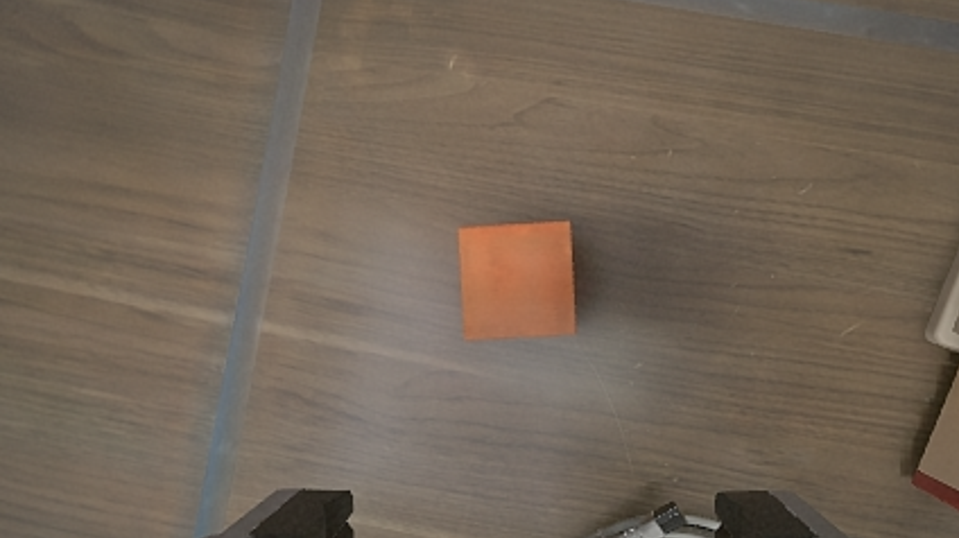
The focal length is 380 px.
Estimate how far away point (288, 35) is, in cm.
23.2
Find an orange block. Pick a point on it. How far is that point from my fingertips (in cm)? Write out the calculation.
Where the fingertips would meet: at (533, 518), depth ≈ 8.4 cm
Orange block: at (510, 290), depth ≈ 17.9 cm
Ahead = object depth - fingertip depth = 17.9 - 8.4 = 9.5 cm
Right of the fingertips ≈ -1.2 cm
Down from the fingertips ≈ -5.0 cm
Total distance = sqrt(ahead^2 + right^2 + down^2) = sqrt(9.5^2 + (-1.2)^2 + (-5.0)^2) = 10.8 cm
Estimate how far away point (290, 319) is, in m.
0.23
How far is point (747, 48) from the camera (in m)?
0.23
